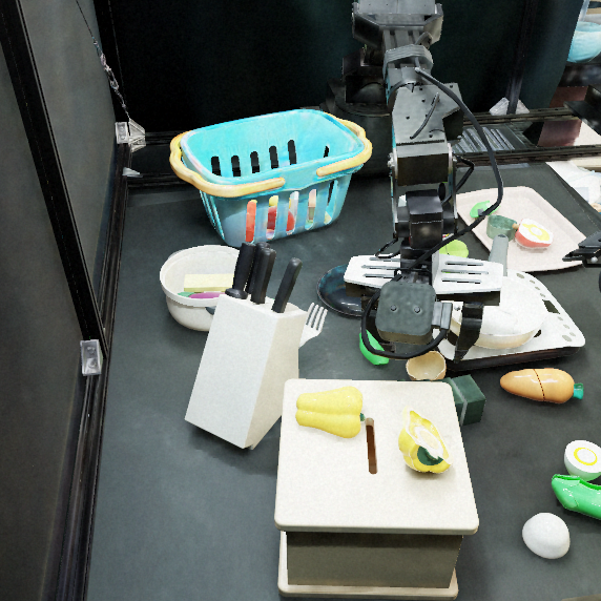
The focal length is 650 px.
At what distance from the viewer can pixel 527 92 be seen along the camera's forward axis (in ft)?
4.364

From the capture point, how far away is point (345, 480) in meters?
0.506

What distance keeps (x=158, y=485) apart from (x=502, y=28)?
3.455ft

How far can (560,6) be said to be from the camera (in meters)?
1.274

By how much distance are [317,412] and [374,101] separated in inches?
27.84

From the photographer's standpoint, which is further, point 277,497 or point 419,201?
point 419,201

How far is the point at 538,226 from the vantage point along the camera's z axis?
0.956 metres

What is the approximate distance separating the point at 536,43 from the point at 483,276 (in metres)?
0.857

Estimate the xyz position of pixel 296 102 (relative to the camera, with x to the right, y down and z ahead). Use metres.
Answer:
(-0.007, -0.395, 1.313)

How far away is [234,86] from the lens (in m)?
1.239

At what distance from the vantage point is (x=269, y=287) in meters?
0.887

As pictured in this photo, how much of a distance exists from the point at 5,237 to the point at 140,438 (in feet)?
0.863

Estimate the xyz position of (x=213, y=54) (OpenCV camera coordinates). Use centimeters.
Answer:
(-15.5, -44.1, 118.0)

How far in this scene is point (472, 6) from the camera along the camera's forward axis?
119.3 centimetres

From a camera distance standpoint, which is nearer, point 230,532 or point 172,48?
point 230,532

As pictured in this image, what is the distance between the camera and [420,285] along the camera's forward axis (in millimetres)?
559

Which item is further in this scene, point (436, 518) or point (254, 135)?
point (254, 135)
